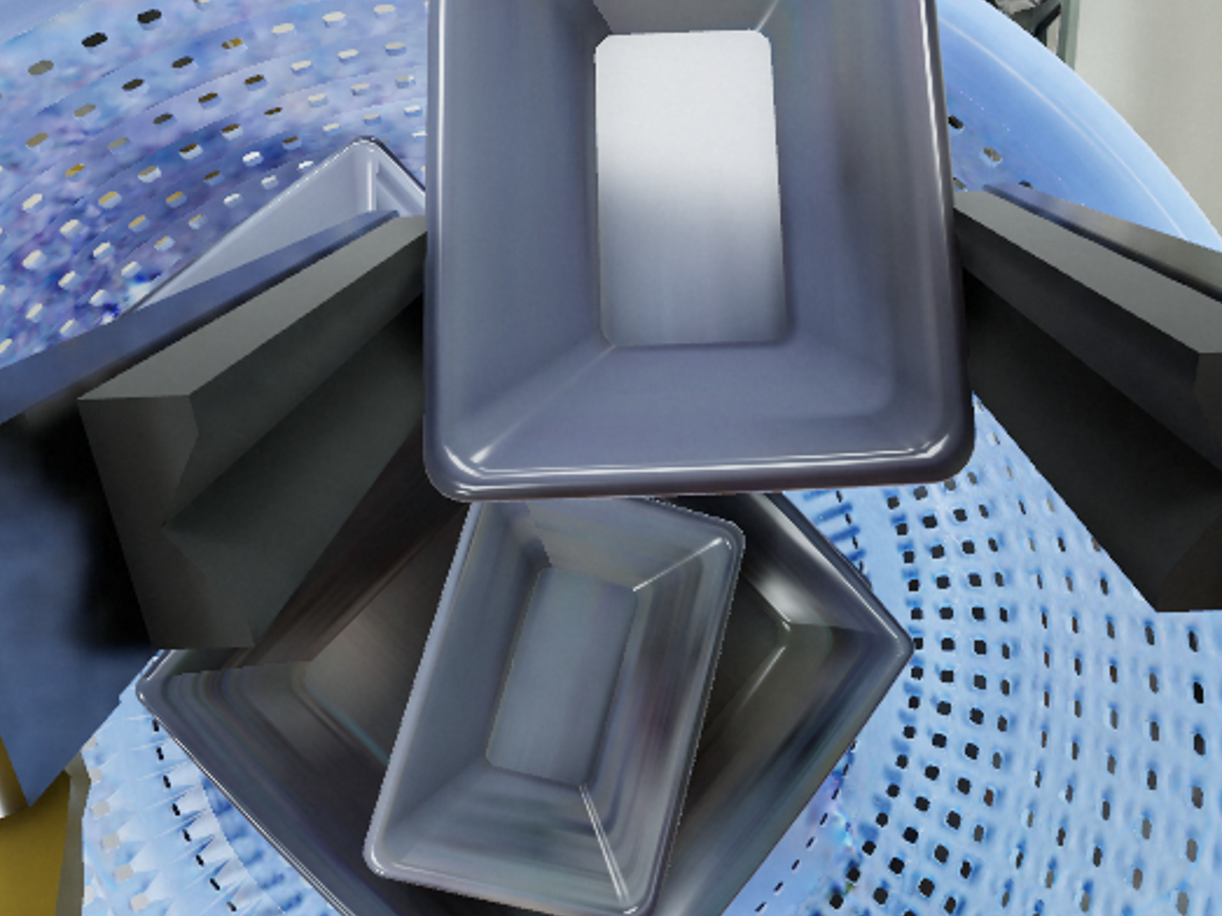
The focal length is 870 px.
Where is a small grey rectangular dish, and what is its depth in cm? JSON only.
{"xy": [508, 765], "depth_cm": 21.5}
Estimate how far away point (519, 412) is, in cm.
11.2
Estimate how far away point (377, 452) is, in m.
0.089
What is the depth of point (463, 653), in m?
0.205
